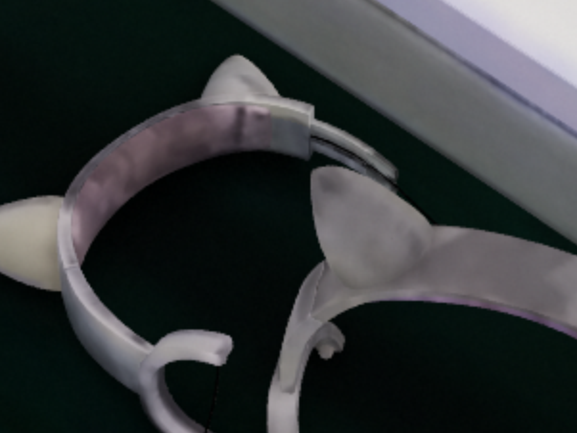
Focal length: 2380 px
[INFO] the spot at (127, 89) depth value: 1050 mm.
[INFO] the spot at (252, 83) depth value: 1023 mm.
[INFO] the spot at (253, 430) depth value: 957 mm.
[INFO] the spot at (142, 242) depth value: 1004 mm.
[INFO] the spot at (415, 251) depth value: 858 mm.
[INFO] the spot at (6, 173) depth value: 1016 mm.
[INFO] the spot at (551, 186) depth from viewpoint: 542 mm.
